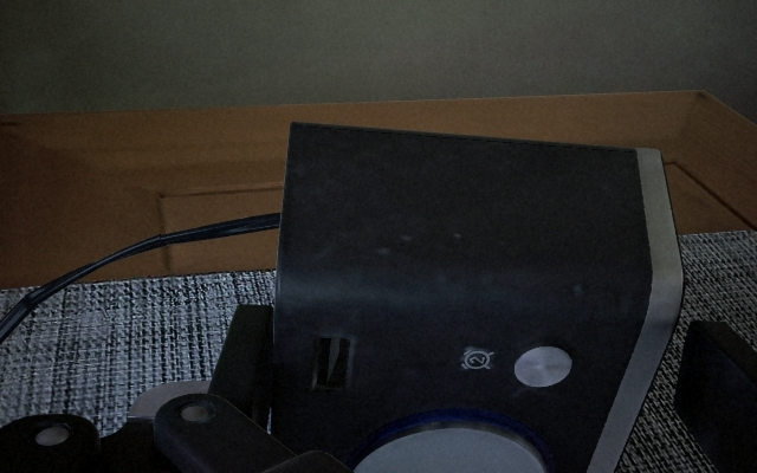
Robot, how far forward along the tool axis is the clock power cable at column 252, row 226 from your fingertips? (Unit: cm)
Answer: 2.5 cm
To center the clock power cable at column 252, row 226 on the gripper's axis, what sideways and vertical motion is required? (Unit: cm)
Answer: 5.0 cm left, 1.6 cm up
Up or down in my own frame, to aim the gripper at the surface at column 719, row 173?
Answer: down
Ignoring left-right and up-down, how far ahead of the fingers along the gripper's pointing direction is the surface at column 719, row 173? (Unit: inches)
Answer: 8.5 in
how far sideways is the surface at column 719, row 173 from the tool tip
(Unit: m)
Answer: 0.158 m right
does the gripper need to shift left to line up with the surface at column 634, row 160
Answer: no
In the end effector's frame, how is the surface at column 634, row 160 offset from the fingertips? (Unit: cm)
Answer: 3.5 cm right, 3.7 cm up, 0.6 cm forward
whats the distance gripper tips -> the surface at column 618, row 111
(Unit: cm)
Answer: 30.4 cm
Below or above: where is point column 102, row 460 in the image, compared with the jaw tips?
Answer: below
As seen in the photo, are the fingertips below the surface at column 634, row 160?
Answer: yes
